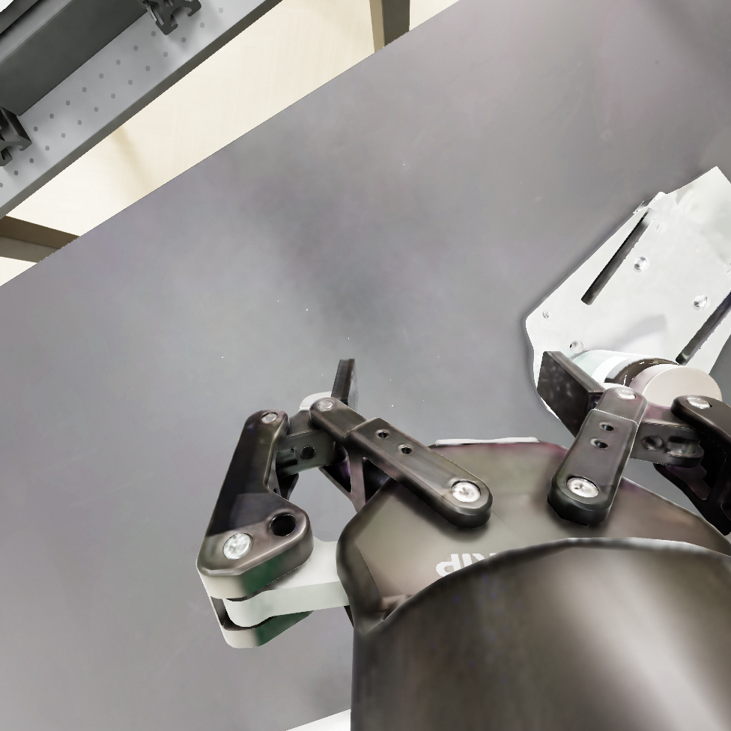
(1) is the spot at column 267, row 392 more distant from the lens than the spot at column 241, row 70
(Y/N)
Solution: N
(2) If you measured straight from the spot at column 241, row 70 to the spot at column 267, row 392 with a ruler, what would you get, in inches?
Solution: About 47.7 in
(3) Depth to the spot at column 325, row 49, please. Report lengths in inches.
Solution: About 42.5 in
